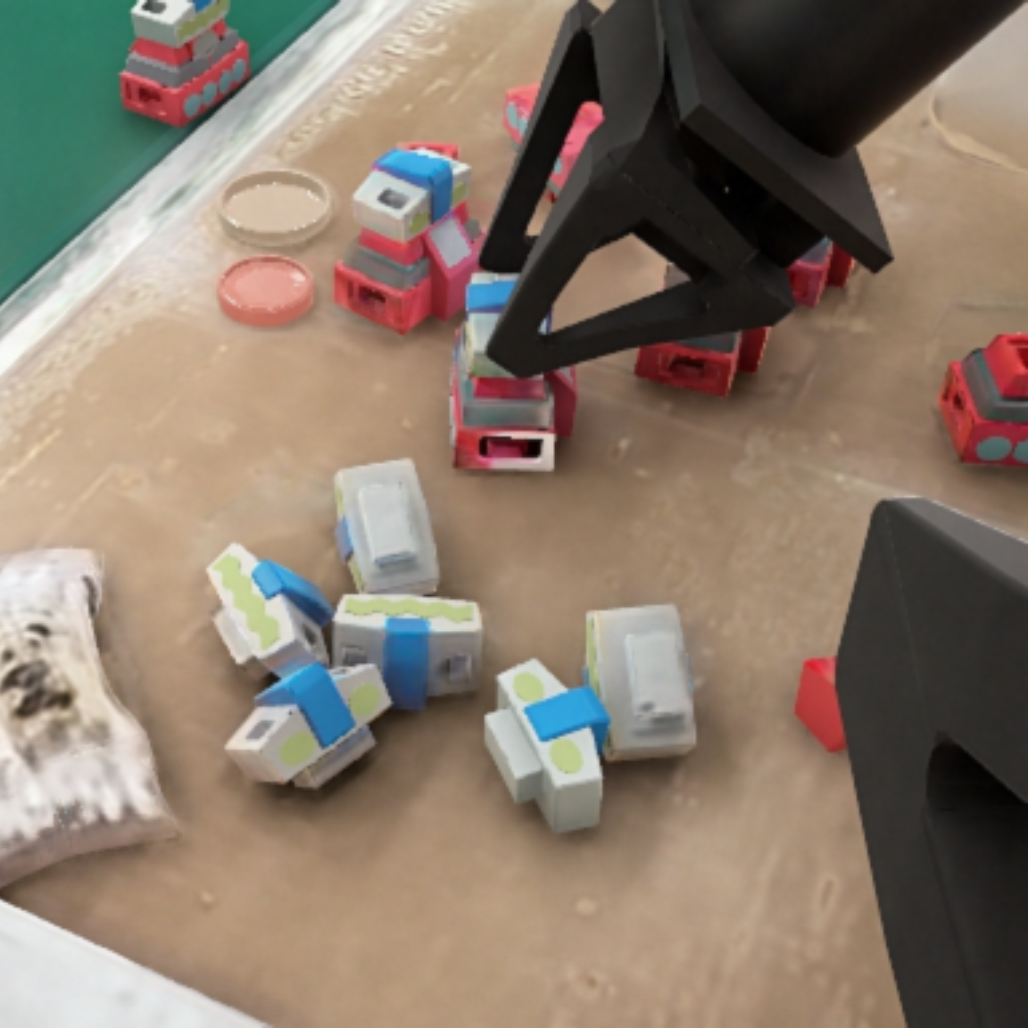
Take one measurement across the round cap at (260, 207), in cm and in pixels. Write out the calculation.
Physical span ≈ 4.1 cm
Opposite edges: (217, 207), (331, 207)
Apparent span = 331 - 217 = 114 px
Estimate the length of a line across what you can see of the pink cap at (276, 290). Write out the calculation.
Physical span ≈ 3.2 cm
Opposite edges: (217, 290), (313, 290)
Apparent span = 313 - 217 = 96 px
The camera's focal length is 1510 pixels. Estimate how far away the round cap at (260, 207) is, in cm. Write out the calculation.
Distance from the camera = focal length · physical span / apparent span = 1510 · 4.1 / 114 = 54.3 cm
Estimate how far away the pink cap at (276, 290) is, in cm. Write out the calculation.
Distance from the camera = focal length · physical span / apparent span = 1510 · 3.2 / 96 = 50.3 cm
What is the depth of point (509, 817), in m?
0.363
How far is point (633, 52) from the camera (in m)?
0.376
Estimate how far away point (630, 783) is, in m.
0.369
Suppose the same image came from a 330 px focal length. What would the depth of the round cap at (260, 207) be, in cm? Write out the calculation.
Distance from the camera = focal length · physical span / apparent span = 330 · 4.1 / 114 = 11.9 cm
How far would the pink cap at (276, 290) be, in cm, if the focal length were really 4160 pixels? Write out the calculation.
Distance from the camera = focal length · physical span / apparent span = 4160 · 3.2 / 96 = 138.7 cm
